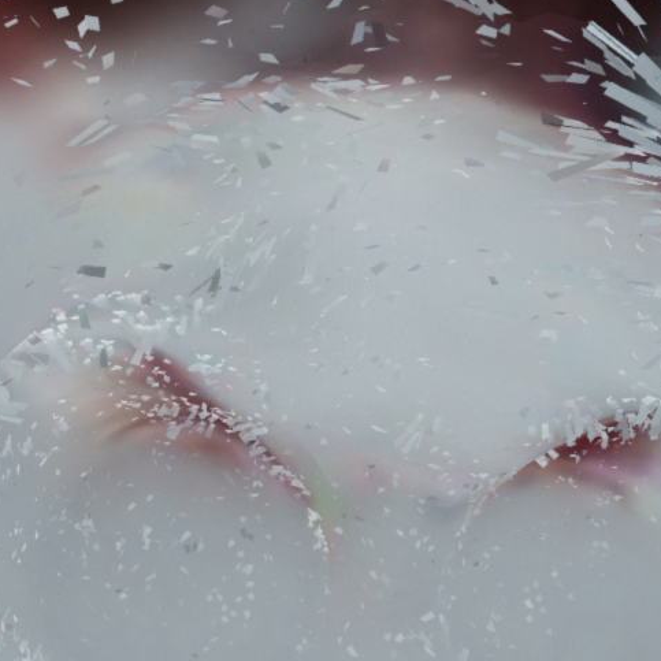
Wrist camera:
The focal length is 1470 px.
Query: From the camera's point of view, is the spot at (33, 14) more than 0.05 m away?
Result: yes
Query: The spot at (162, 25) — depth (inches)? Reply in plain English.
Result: The camera is separated from the spot at (162, 25) by 3.6 in.
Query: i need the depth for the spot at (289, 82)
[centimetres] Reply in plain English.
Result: Looking through the camera, the spot at (289, 82) is about 10.0 cm away.
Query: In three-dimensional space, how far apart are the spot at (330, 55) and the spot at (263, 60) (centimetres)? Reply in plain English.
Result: The vector from the spot at (330, 55) to the spot at (263, 60) has a length of 0.4 cm.
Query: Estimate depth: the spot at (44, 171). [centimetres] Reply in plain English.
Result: The estimated depth of the spot at (44, 171) from the camera is 9.8 cm.
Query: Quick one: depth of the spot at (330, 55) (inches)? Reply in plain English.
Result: The spot at (330, 55) is at a depth of 3.8 in.
